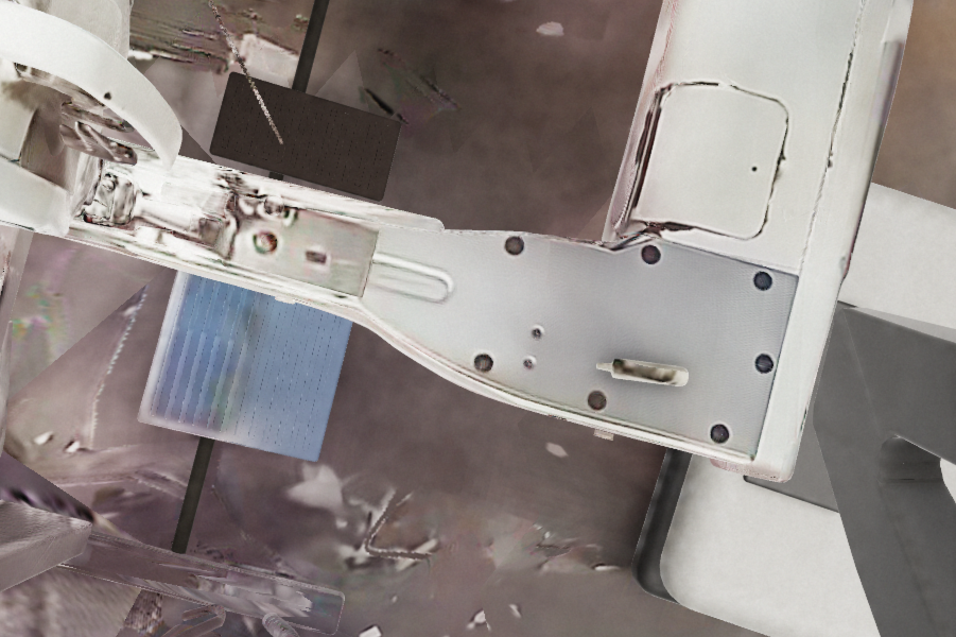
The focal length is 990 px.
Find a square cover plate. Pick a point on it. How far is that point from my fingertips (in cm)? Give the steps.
Where the fingertips would meet: at (398, 361), depth ≈ 10.4 cm
Square cover plate: at (755, 132), depth ≈ 42.4 cm
Ahead = object depth − fingertip depth = 42.4 − 10.4 = 32.0 cm
Right of the fingertips ≈ 14.8 cm
Down from the fingertips ≈ -8.1 cm
Total distance = √(ahead² + right² + down²) = √(32.0² + 14.8² + (-8.1)²) = 36.2 cm
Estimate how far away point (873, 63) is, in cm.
42.5
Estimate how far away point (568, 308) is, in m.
0.417
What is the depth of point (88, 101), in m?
0.221
